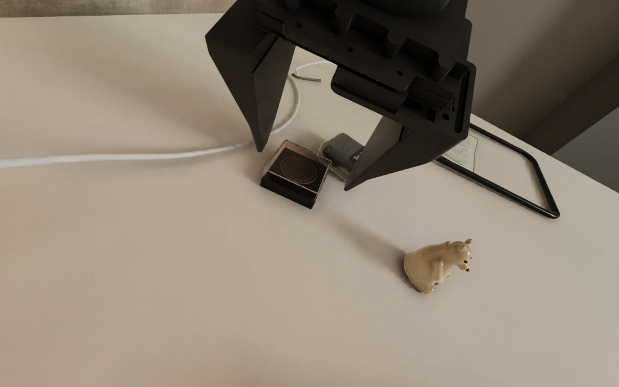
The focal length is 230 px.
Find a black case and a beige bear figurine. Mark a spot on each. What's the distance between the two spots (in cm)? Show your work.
Black case: at (295, 161), depth ≈ 17.1 cm
Beige bear figurine: at (425, 274), depth ≈ 14.4 cm
Difference in the image plane ≈ 11.1 cm
Depth difference = 17.1 - 14.4 = 2.7 cm
Total distance = √(difference in the image plane² + depth difference²) = √(11.1² + 2.7²) = 11.4 cm
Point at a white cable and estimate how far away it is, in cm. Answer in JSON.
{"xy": [56, 159], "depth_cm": 9.8}
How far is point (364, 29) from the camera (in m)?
0.086
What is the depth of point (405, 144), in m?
0.107
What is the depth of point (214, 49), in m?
0.100
